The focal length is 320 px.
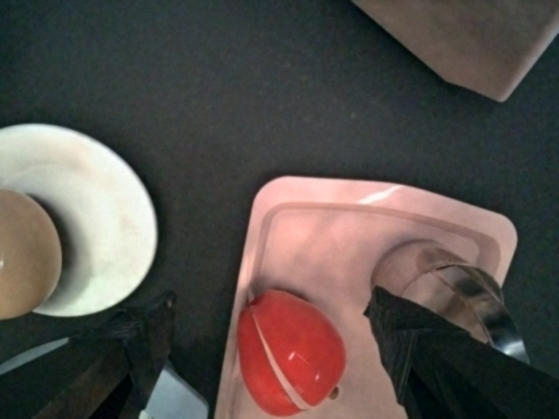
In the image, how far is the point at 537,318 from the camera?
209mm

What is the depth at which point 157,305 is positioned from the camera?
88 mm

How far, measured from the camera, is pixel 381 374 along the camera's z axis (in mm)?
208

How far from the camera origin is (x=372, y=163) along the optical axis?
0.570 feet

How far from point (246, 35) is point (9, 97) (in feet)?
0.381

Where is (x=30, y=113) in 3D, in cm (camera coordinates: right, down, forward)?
(-12.0, -4.6, 15.5)

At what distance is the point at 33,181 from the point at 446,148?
21.4 centimetres

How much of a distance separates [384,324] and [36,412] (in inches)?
2.98

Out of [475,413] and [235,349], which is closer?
[475,413]

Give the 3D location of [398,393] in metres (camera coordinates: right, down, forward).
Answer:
(0.030, 0.046, 0.081)

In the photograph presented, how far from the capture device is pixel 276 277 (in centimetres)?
18.5

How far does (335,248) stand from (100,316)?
0.141 meters

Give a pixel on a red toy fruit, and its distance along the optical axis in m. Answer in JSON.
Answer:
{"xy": [288, 318], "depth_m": 0.151}

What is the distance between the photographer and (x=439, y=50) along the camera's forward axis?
13.8 cm

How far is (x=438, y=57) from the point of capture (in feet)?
0.471

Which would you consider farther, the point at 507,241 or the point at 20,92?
the point at 507,241

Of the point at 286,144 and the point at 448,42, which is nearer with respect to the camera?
the point at 448,42

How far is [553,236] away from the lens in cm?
19.4
